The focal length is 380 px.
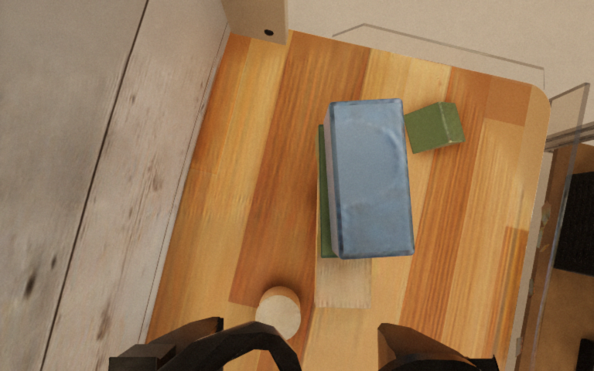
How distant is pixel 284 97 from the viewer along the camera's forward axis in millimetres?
278

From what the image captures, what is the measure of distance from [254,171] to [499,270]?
7.42 inches

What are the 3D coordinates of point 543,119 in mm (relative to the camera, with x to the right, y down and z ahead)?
(181, -48, 279)

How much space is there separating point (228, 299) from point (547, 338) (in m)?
0.609

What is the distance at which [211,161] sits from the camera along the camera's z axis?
274 millimetres

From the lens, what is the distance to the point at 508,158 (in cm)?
27.6

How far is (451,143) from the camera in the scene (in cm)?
26.2

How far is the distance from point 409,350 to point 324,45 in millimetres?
232

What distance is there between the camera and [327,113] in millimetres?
150

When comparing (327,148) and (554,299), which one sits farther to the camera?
(554,299)

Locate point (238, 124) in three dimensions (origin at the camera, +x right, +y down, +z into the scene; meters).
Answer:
(-0.042, -0.044, 0.276)

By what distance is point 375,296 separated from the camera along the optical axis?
0.878 ft

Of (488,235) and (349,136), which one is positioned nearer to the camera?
(349,136)

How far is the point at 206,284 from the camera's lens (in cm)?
26.7

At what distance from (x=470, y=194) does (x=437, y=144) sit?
4.7cm

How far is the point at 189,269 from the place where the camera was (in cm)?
26.8

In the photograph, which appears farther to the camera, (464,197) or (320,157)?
(464,197)
